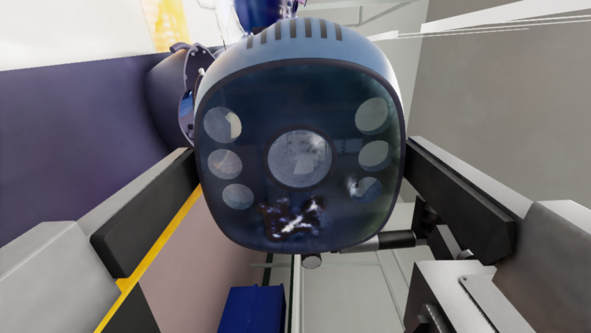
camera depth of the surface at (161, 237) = 0.197m.
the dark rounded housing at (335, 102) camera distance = 0.063m.
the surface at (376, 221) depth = 0.083m.
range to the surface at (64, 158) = 0.118m.
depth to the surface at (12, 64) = 0.101m.
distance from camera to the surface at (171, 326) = 1.345m.
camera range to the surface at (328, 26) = 0.070m.
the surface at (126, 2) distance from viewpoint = 0.169m.
